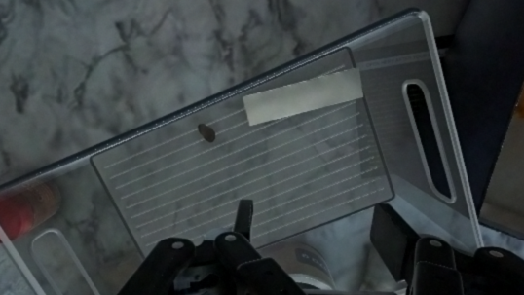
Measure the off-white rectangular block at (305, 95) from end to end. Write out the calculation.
Actual size ≈ 9.5 cm
Edges: (245, 111), (361, 82)
Apparent size = sqrt((361 - 245)^2 + (111 - 82)^2) = 120 px
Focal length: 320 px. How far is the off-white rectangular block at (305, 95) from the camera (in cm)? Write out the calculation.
Distance = focal length * actual size / apparent size = 320 * 9.5 / 120 = 25.3 cm
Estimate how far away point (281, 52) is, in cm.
27.1
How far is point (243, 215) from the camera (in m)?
0.14
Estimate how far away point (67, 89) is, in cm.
28.1
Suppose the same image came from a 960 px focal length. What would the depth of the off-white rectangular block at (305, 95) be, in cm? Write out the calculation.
Distance = focal length * actual size / apparent size = 960 * 9.5 / 120 = 76.0 cm
